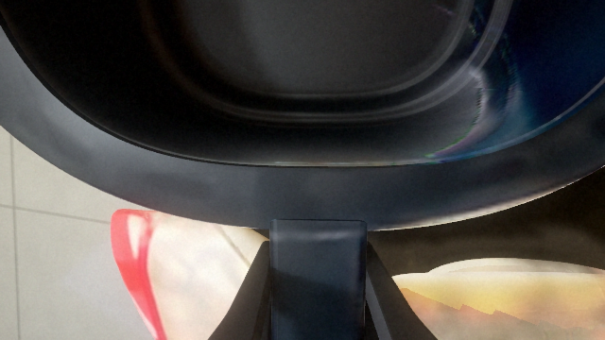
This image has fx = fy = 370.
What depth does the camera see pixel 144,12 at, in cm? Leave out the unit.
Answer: 16.2
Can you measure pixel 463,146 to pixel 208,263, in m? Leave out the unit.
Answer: 0.142
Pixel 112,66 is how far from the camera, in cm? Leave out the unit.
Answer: 12.9
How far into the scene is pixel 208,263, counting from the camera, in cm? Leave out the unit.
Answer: 19.2
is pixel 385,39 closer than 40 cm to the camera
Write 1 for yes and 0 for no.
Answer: 1
